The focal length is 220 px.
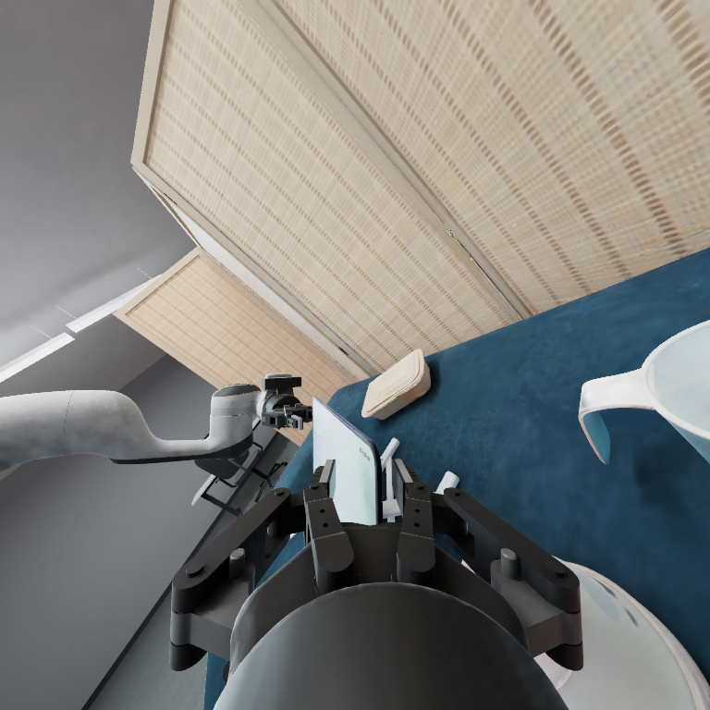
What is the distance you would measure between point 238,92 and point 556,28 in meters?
0.618

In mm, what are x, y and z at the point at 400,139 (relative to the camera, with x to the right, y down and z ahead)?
(97, -460, 469)

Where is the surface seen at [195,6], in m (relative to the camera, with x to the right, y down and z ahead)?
(-0.335, -0.731, 0.463)

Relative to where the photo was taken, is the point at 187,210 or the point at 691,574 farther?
the point at 187,210

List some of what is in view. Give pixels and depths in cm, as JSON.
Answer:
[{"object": "beige lidded food box", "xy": [415, 390], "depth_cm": 42.9}, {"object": "light blue mug", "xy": [660, 380], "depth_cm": 12.2}]

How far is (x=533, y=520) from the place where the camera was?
0.630 ft

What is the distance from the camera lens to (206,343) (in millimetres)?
1068

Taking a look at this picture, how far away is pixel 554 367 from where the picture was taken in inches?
10.60

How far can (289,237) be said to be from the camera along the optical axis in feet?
2.131

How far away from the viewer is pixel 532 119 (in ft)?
1.041

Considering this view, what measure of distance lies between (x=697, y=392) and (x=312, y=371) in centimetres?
119.2

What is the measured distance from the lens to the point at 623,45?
0.232 m

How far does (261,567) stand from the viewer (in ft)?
0.319

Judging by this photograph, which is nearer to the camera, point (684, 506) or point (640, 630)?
point (640, 630)

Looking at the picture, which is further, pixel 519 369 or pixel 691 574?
pixel 519 369

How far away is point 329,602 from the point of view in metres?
0.043

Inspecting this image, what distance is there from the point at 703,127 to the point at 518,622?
492 millimetres

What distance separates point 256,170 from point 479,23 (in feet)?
1.713
